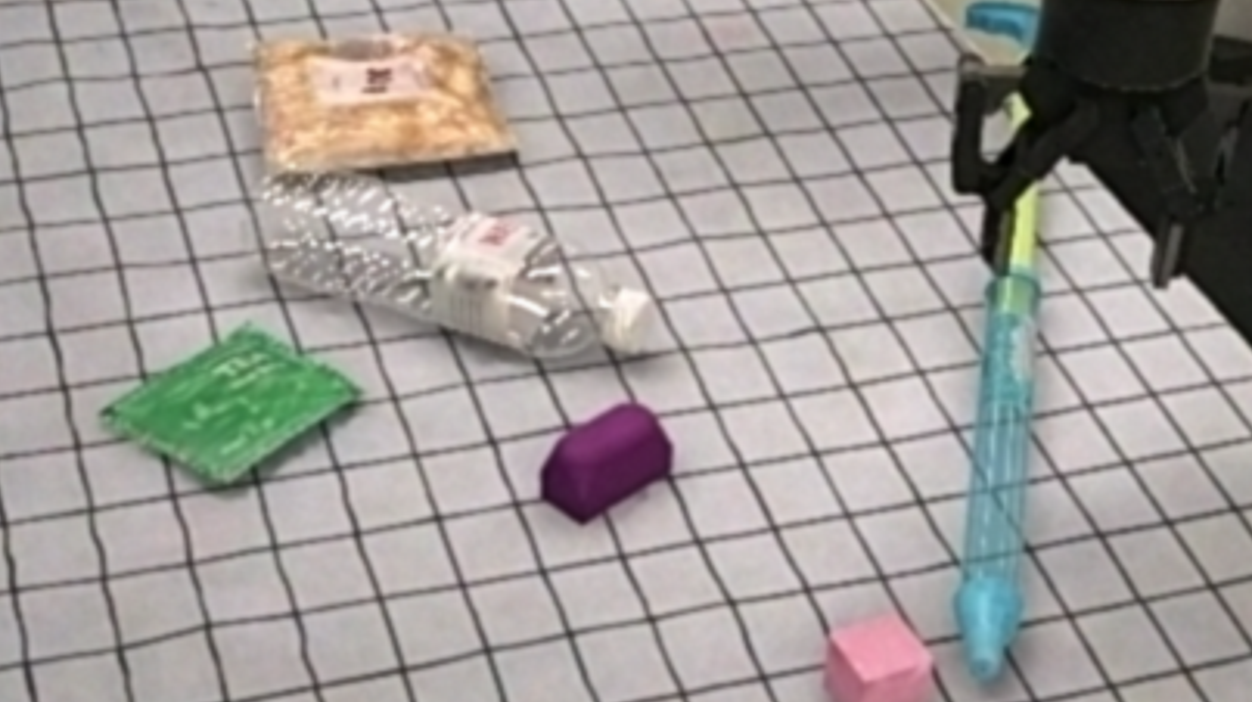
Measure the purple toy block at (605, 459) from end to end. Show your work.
Physical size ≈ 6.8 cm
Edges: (541, 499), (661, 426)
Size in pixels = √((661 - 541)² + (499 - 426)²) = 140 px
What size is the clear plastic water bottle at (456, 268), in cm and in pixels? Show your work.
Physical size ≈ 20.3 cm
Edges: (242, 202), (608, 315)
Size in pixels = √((608 - 242)² + (315 - 202)²) = 383 px
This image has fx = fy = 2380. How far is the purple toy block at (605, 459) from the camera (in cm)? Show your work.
Depth = focal length × physical size / size in pixels = 2380 × 6.8 / 140 = 115.6 cm
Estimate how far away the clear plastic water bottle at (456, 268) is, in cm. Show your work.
Depth = focal length × physical size / size in pixels = 2380 × 20.3 / 383 = 126.1 cm
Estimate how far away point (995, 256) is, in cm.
108.8
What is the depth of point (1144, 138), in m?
1.033
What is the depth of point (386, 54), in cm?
139.7
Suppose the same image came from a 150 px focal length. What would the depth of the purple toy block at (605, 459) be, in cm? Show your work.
Depth = focal length × physical size / size in pixels = 150 × 6.8 / 140 = 7.3 cm
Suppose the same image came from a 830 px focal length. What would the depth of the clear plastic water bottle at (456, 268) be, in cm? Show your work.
Depth = focal length × physical size / size in pixels = 830 × 20.3 / 383 = 44.0 cm
